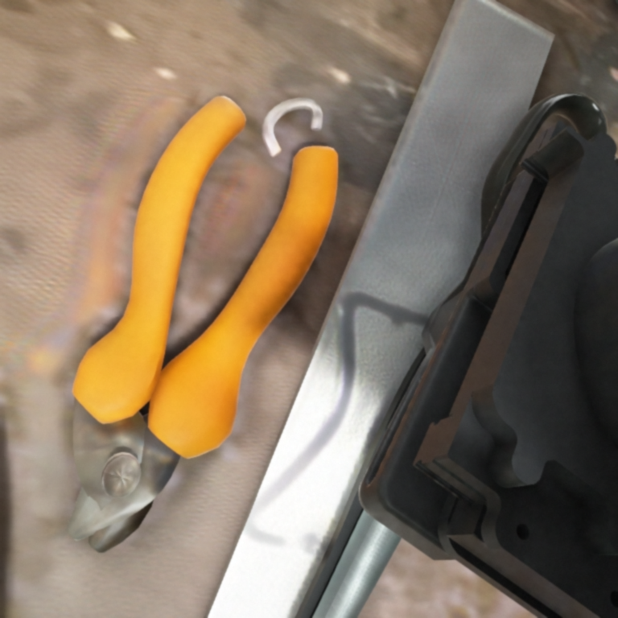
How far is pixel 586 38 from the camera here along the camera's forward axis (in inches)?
10.58

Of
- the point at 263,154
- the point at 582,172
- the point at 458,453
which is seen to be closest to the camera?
the point at 458,453

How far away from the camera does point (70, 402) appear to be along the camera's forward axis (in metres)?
0.198

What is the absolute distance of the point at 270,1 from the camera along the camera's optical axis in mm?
234

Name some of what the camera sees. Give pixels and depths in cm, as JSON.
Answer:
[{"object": "white hook", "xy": [268, 125], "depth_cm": 22.1}, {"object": "orange pliers", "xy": [146, 458], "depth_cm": 18.5}]

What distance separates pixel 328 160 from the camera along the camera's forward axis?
211mm

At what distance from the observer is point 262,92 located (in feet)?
0.750

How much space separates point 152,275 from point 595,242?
0.421 feet

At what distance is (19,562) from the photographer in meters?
0.189

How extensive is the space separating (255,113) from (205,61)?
0.088 ft

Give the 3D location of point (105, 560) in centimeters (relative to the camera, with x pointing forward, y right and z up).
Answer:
(19.5, -6.6, -8.2)

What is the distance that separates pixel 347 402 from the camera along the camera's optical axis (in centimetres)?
21.4

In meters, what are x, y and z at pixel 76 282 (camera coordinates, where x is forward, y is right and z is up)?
(0.204, -0.079, 0.009)

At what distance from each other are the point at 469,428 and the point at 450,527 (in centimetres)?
2.0

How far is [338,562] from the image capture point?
0.194m

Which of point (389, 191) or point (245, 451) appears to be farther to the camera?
point (389, 191)

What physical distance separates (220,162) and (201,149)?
22mm
